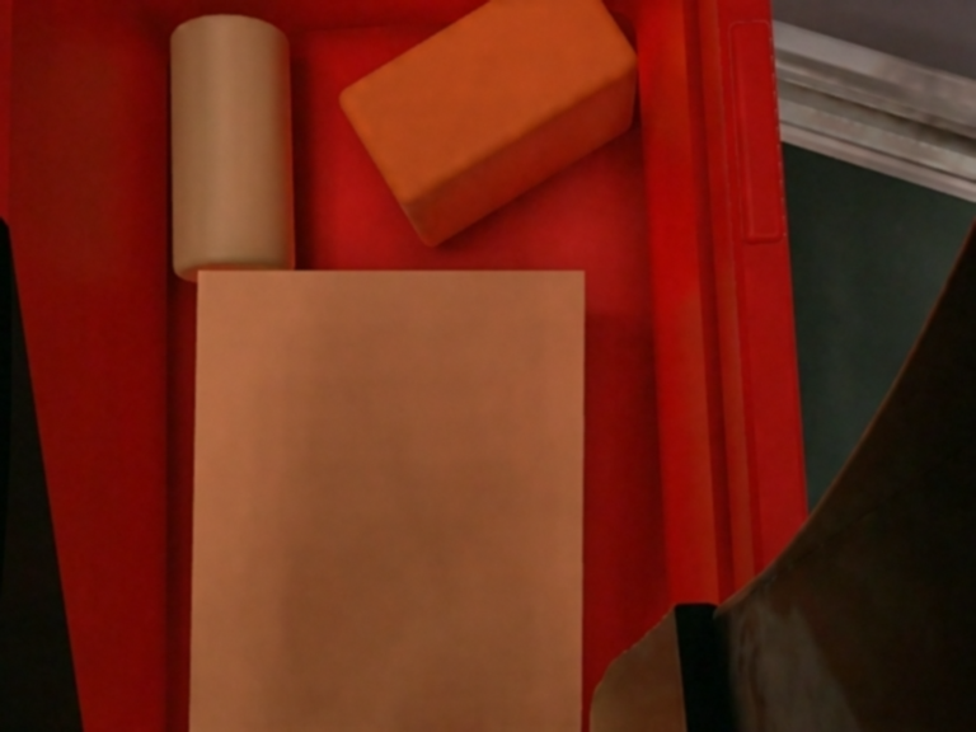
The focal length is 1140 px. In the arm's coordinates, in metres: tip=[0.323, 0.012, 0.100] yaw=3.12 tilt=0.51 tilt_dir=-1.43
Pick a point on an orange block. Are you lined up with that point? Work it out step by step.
Orange block: pixel (502, 78)
Spot straight below the gripper: (419, 607)
Offset right in the image ≈ 0.013 m
Offset up in the image ≈ 0.081 m
Image right, in the arm's axes = (cos(yaw), sin(yaw)) = (cos(3.12), sin(3.12)) = (-1.000, 0.022)
Image up, in the arm's axes = (-sin(yaw), cos(yaw)) = (-0.022, -1.000)
Move = offset right × image right + offset up × image up = 0.013 × (-1.000, 0.022) + 0.081 × (-0.022, -1.000) = (-0.015, -0.081) m
Target = tip + move = (0.323, 0.012) + (-0.015, -0.081) = (0.308, -0.069) m
Distance to move = √((-0.015)² + (-0.081)²) = 0.082 m
Lined up (within 0.02 m)? 0.082 ≥ 0.02, so no
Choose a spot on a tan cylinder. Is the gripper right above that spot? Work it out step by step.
Tan cylinder: pixel (211, 200)
Spot straight below the gripper: (419, 607)
Offset right in the image ≈ -0.036 m
Offset up in the image ≈ 0.066 m
Image right, in the arm's axes = (cos(yaw), sin(yaw)) = (cos(3.12), sin(3.12)) = (-1.000, 0.022)
Image up, in the arm's axes = (-sin(yaw), cos(yaw)) = (-0.022, -1.000)
Move = offset right × image right + offset up × image up = -0.036 × (-1.000, 0.022) + 0.066 × (-0.022, -1.000) = (0.035, -0.067) m
Target = tip + move = (0.323, 0.012) + (0.035, -0.067) = (0.358, -0.055) m
Distance to move = √(0.035² + (-0.067)²) = 0.076 m
Lined up (within 0.02 m)? 0.076 ≥ 0.02, so no
